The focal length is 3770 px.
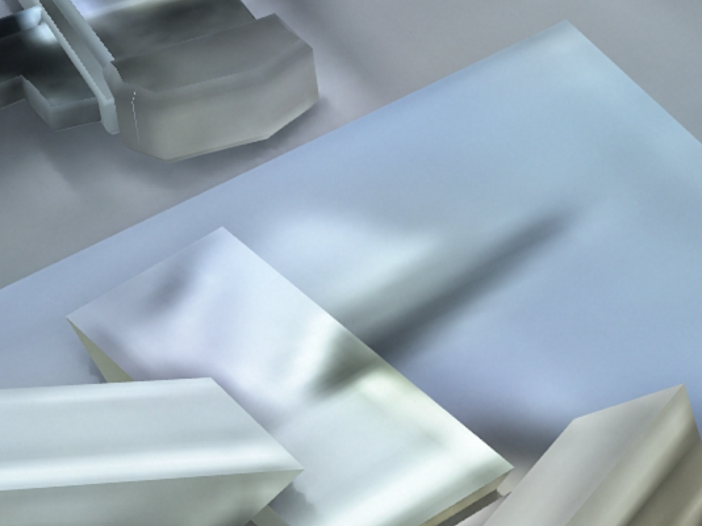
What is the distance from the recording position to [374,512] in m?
0.530

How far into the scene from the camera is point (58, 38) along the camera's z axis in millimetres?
675

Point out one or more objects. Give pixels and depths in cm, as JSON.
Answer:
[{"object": "block", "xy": [20, 462], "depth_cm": 51.6}]

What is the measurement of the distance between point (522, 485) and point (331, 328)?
10.1 centimetres

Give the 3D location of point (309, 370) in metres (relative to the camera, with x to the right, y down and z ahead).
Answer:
(-0.006, 0.016, 0.562)

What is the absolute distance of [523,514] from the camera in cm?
46.8

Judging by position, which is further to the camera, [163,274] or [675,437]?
[163,274]

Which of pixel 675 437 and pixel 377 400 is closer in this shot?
pixel 675 437

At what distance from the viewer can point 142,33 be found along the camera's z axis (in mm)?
664

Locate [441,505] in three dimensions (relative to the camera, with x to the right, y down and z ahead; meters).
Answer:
(0.013, 0.034, 0.527)

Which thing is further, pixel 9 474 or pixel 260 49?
pixel 260 49

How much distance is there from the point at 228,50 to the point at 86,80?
0.026 m

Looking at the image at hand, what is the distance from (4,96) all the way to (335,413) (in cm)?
13.7

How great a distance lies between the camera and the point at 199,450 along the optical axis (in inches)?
20.84

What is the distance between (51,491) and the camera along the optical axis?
1.675ft

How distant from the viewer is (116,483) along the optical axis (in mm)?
515

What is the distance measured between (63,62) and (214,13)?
0.092 ft

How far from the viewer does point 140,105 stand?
0.646 metres
